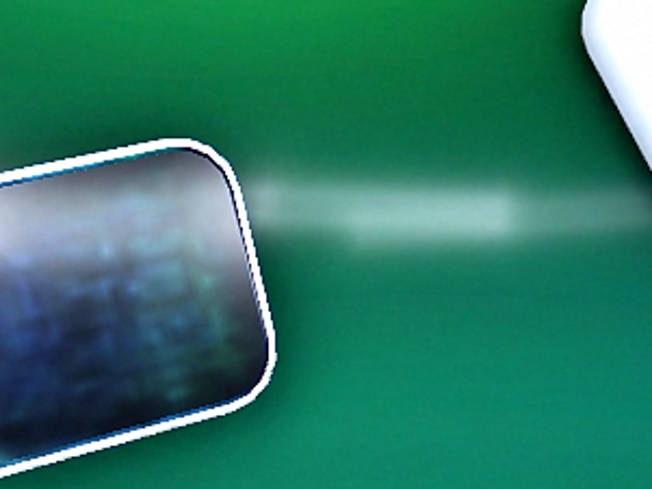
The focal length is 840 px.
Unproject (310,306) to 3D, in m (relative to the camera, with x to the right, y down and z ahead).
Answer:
(-0.002, 0.009, 0.125)

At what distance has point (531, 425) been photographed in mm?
137

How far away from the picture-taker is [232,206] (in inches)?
4.34

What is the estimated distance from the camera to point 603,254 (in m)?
0.143

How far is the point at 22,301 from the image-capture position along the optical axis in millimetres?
100

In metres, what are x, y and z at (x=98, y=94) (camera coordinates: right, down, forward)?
(-0.032, -0.021, 0.116)

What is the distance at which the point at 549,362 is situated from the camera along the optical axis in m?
0.138

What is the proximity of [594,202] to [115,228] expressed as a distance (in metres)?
0.079

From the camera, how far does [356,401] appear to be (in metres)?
0.127

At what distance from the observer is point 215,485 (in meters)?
0.119

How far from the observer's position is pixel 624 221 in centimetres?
14.4

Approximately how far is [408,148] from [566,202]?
2.8cm

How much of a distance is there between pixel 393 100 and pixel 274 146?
0.067 ft

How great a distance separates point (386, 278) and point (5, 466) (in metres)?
0.062

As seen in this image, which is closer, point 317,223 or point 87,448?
point 87,448

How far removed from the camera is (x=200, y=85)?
0.121 metres

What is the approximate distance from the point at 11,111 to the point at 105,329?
0.111 feet

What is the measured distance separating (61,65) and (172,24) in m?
0.017

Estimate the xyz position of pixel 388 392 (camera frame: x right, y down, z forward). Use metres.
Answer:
(0.009, 0.023, 0.129)

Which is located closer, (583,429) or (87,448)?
(87,448)
